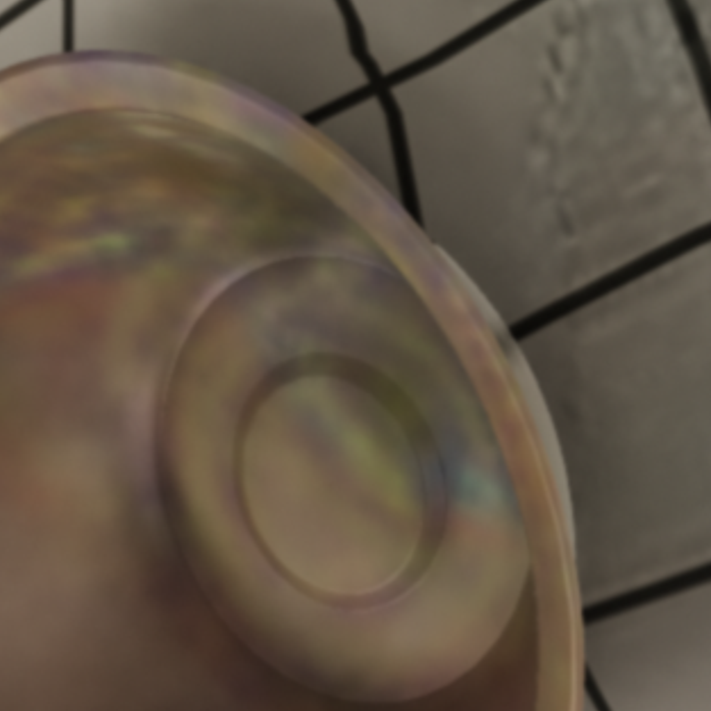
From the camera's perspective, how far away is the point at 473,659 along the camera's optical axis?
0.260 meters

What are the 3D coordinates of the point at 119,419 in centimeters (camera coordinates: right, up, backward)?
(-3.8, -1.0, -28.8)

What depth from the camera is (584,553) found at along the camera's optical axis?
0.807ft

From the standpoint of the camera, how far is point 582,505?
0.803 ft

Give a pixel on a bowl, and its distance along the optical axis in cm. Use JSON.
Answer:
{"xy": [139, 332], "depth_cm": 28.2}

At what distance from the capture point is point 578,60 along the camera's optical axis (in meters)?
0.234

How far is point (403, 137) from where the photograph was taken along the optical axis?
0.252m

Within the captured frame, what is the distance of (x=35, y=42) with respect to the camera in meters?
0.290

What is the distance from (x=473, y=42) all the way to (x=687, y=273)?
0.045m

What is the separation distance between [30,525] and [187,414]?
0.101 ft

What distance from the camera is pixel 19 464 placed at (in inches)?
11.21

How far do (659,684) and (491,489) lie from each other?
3.7cm

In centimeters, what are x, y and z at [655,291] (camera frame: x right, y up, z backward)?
(4.0, 0.9, -23.3)

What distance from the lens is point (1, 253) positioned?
0.873ft
